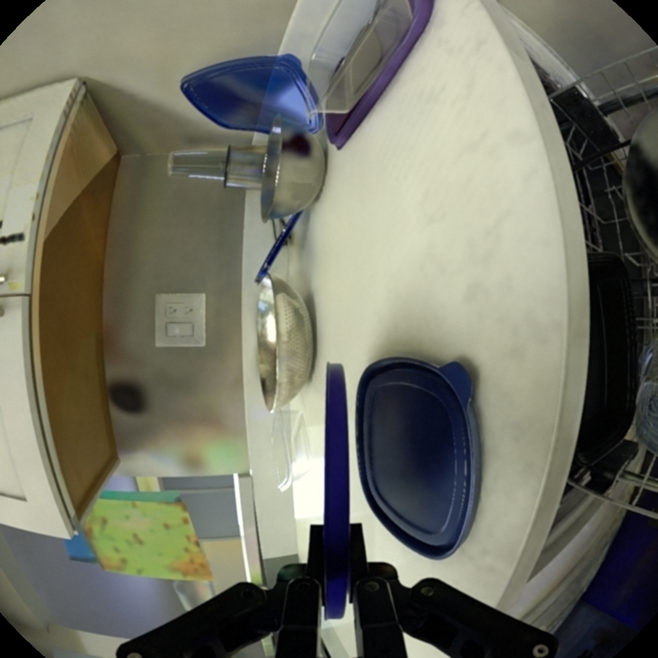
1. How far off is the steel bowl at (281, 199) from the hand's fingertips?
43.3 centimetres.
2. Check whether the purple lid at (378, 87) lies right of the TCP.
Yes.
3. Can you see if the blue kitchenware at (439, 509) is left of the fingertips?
No.
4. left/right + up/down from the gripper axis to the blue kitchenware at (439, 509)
8.5 centimetres right and 4.4 centimetres down.
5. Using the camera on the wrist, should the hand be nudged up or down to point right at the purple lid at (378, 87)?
Up.
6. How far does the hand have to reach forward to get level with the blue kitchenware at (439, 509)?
7.4 centimetres.
